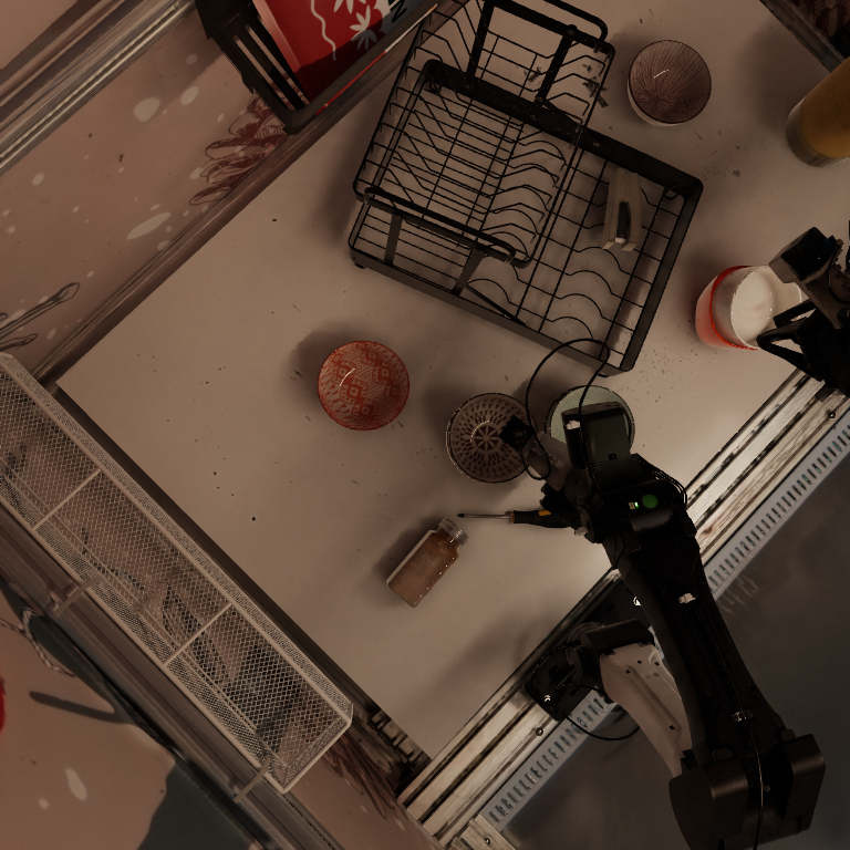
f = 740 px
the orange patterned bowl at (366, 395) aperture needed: 11.8 cm
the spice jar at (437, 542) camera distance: 94.6 cm
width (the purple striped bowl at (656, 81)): 11.8 cm
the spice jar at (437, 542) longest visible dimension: 10.1 cm
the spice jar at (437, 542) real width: 5.3 cm
